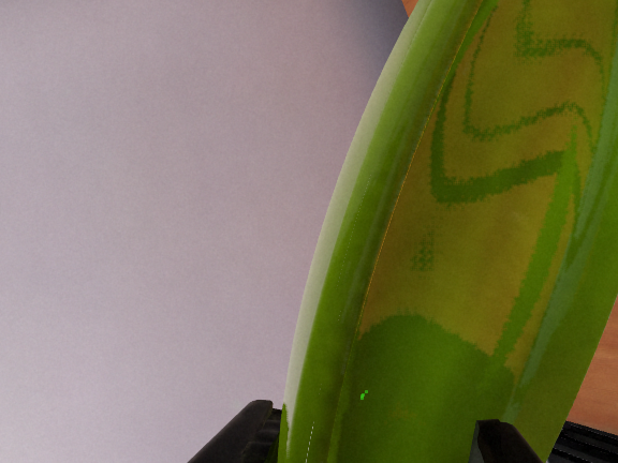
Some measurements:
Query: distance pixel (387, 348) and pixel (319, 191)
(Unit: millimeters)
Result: About 634 millimeters
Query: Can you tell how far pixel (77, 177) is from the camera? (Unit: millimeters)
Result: About 660 millimeters
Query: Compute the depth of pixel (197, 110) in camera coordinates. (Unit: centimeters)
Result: About 69.6 centimeters
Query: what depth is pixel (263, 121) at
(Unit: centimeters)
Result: About 71.4 centimeters
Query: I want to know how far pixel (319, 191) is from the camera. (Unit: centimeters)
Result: About 72.5 centimeters
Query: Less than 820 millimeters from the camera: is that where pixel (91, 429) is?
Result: Yes
